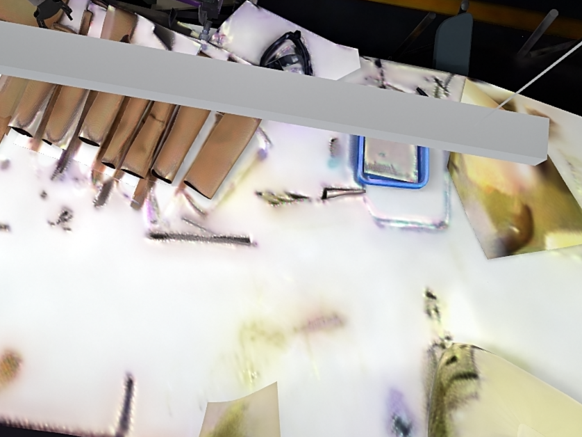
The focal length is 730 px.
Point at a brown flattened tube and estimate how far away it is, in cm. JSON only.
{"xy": [216, 166], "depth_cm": 215.9}
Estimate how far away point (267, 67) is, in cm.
220.2
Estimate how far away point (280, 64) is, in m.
2.219
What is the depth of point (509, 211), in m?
2.284
